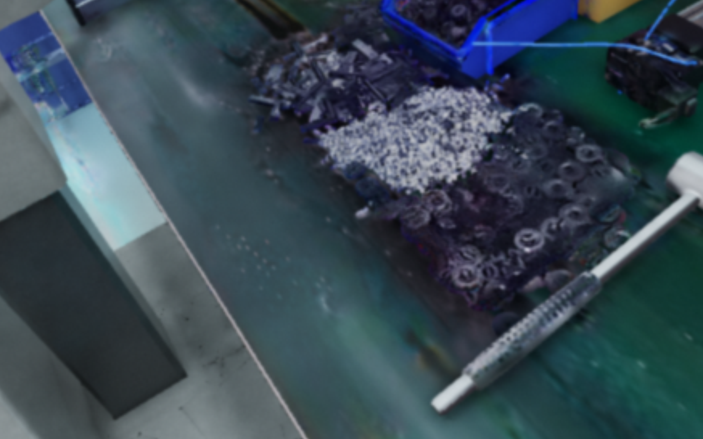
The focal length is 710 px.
The spot at (320, 192) and the spot at (298, 106): distance? Give it in metres. Answer in JSON.
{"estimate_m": 0.108}

Quick one: depth of the spot at (243, 381)? Give it in metres. Answer in JSON.
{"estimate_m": 1.026}

Please determine how far apart the spot at (597, 266) and the spot at (160, 123) are. Give it in metres. Answer in JSON.
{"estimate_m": 0.423}

How far into the scene is the spot at (298, 106), counting from the camera? Give it in metres. Answer in JSON.
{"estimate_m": 0.657}

What's the depth of the spot at (597, 266) in this frame? Give it in metres. Answer in JSON.
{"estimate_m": 0.486}

Pick the nearer of the spot at (475, 324) and the spot at (320, 192). Answer in JSON.
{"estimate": "spot at (475, 324)"}

Compute the depth of the spot at (160, 123) in camera coordinates. Give it in metres. Answer in JSON.
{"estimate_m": 0.687}

